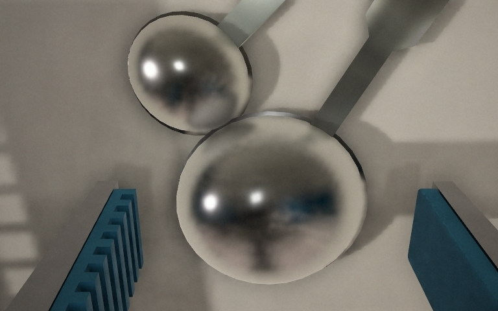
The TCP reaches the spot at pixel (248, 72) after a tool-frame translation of 0.005 m left, 0.025 m up and 0.017 m forward.
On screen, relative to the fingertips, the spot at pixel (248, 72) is higher.
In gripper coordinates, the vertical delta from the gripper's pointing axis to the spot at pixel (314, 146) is 0.013 m up.
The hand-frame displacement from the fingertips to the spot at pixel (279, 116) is 0.001 m right, 0.016 m up and 0.015 m forward.
